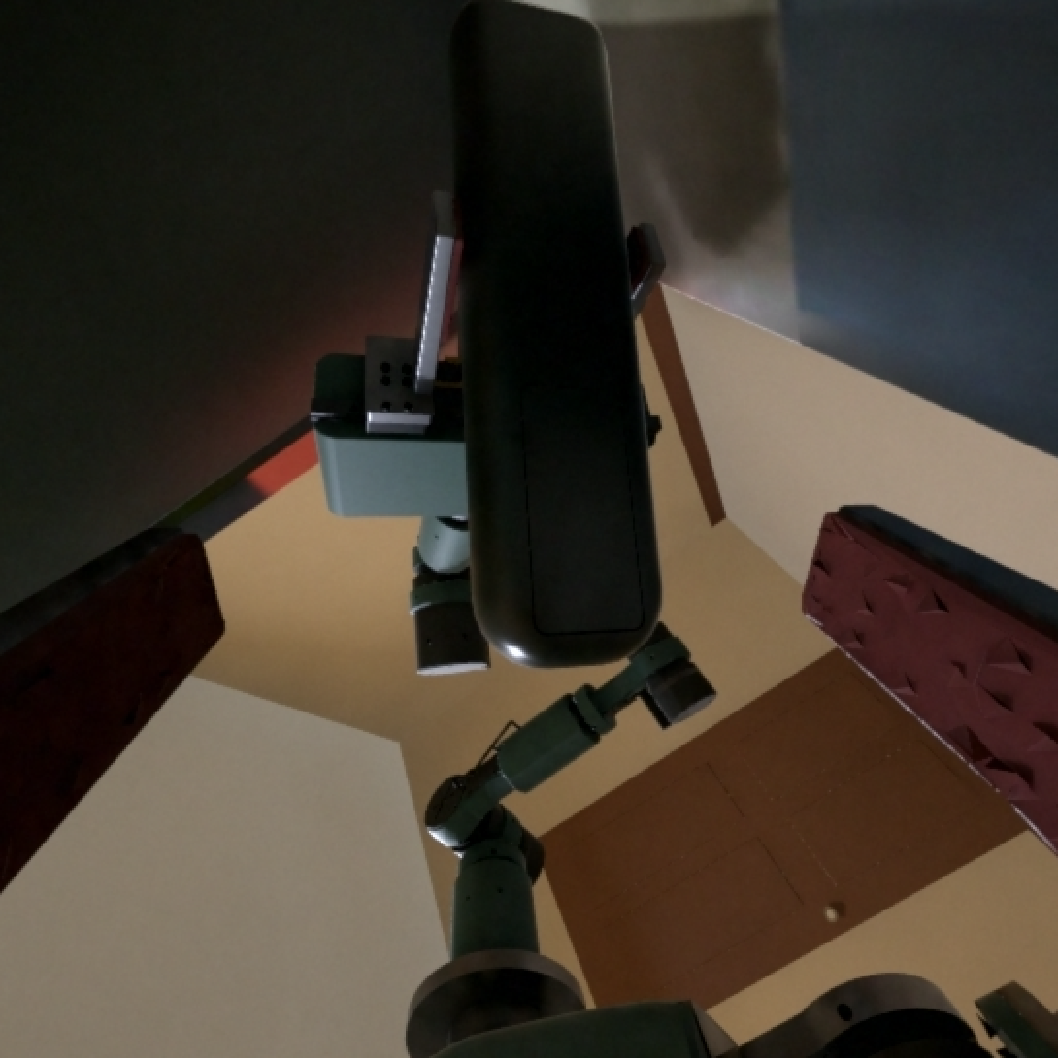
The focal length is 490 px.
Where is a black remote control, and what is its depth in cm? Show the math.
Pixel: (517, 82)
Edge pixels: (460, 333), (634, 325)
Apparent size = sqrt((634 - 460)^2 + (333 - 325)^2) = 174 px
Actual size ≈ 4.9 cm
Depth = focal length * actual size / apparent size = 490 * 4.9 / 174 = 13.8 cm
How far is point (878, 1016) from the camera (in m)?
0.279
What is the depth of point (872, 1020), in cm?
28.0
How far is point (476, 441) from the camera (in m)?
0.128
